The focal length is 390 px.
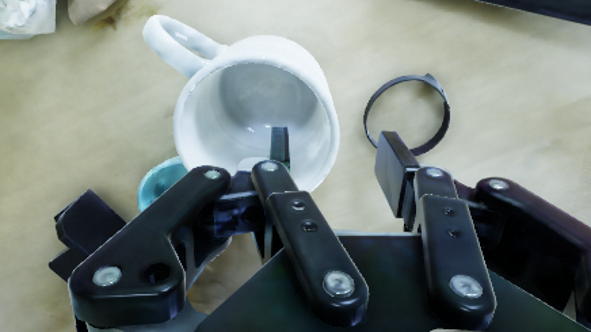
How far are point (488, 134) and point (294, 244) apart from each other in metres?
0.253

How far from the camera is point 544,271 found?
11.7cm

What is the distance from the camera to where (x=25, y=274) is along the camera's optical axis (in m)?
0.370

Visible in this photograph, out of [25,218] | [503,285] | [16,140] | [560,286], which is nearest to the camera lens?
[503,285]

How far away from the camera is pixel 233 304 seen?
0.082 m

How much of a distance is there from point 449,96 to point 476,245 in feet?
0.695

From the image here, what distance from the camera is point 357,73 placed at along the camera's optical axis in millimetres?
276

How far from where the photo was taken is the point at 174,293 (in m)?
0.082

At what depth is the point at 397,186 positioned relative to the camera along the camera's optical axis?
0.484 feet

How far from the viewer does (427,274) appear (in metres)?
0.090

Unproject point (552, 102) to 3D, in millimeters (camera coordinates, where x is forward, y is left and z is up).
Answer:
(283, -181, 46)

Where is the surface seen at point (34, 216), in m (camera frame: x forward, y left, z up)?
(0.339, 0.229, -0.044)

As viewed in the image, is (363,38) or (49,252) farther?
(49,252)

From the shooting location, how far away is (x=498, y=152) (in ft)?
0.991

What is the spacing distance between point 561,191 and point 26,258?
0.463 meters

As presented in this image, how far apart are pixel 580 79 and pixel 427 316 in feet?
0.893

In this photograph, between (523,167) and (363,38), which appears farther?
(523,167)

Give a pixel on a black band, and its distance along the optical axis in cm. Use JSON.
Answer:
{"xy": [434, 84], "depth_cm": 26.1}
